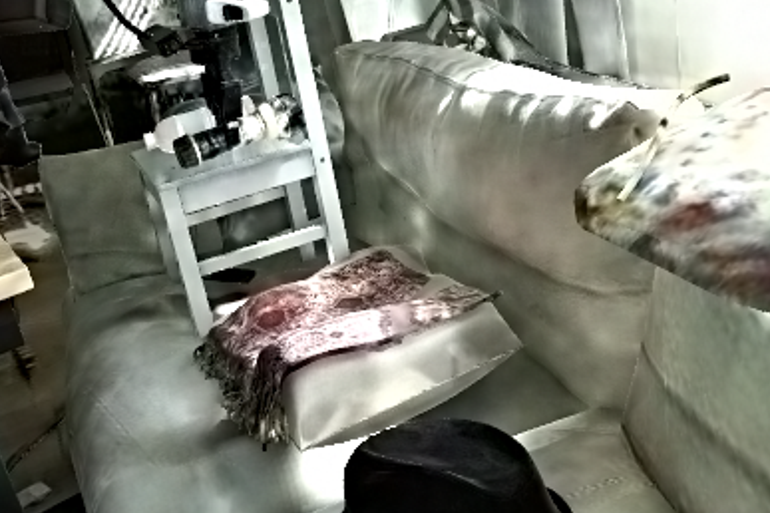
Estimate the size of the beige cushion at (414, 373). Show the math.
Real size ≈ 32.0 cm
Edges: (286, 417), (518, 338)
Apparent size = √((518 - 286)² + (417 - 338)²) = 245 px
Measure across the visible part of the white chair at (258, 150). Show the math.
Real size ≈ 31.4 cm
Edges: (139, 175), (325, 137)
Apparent size = √((325 - 139)² + (175 - 137)²) = 190 px
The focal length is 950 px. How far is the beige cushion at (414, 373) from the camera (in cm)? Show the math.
Distance from the camera = focal length × real size / apparent size = 950 × 32.0 / 245 = 124.1 cm
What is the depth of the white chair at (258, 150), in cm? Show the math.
Distance from the camera = focal length × real size / apparent size = 950 × 31.4 / 190 = 157.0 cm
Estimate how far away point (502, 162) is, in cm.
129.6
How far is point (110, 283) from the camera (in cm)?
183.5
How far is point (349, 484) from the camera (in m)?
1.033
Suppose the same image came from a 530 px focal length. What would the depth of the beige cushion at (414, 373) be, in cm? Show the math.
Distance from the camera = focal length × real size / apparent size = 530 × 32.0 / 245 = 69.2 cm
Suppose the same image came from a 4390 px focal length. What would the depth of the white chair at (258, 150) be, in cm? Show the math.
Distance from the camera = focal length × real size / apparent size = 4390 × 31.4 / 190 = 725.5 cm
